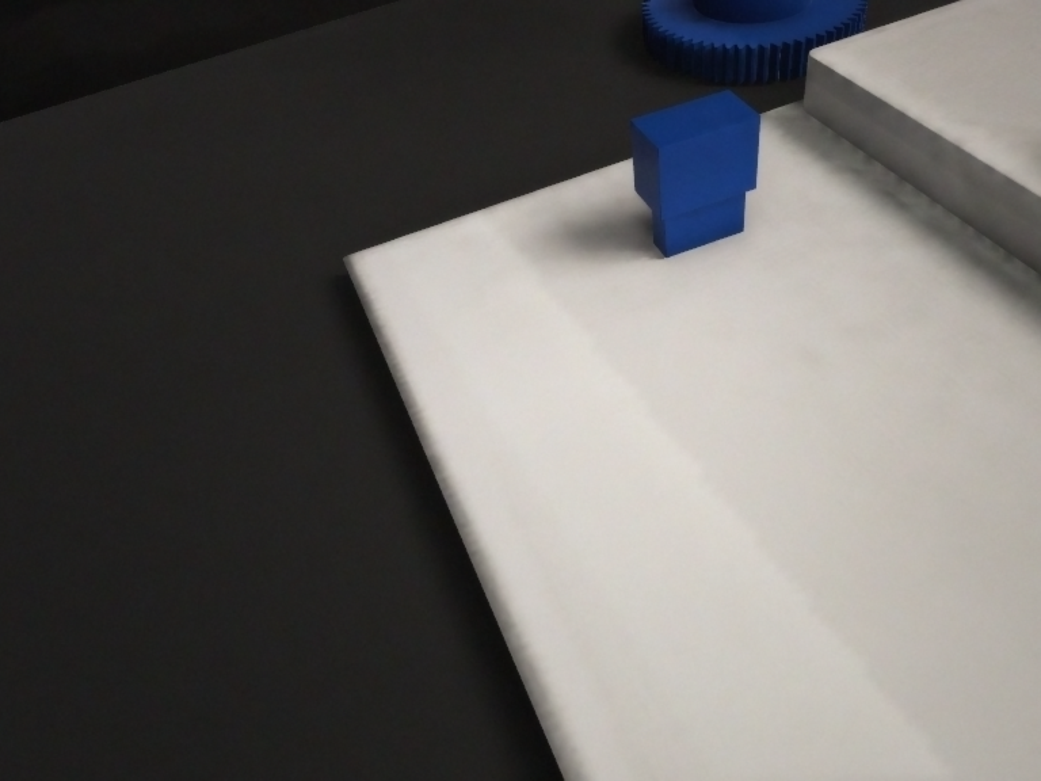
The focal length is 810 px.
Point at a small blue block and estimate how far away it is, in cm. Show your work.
Position in the image: (685, 189)
Endpoints: (681, 103), (723, 238)
Size in pixels = sqrt((723 - 681)^2 + (238 - 103)^2) = 141 px
True size: about 2.8 cm
Distance = focal length * true size / size in pixels = 810 * 2.8 / 141 = 16.1 cm
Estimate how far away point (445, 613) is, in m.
0.120
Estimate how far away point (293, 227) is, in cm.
19.3
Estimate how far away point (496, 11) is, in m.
0.268
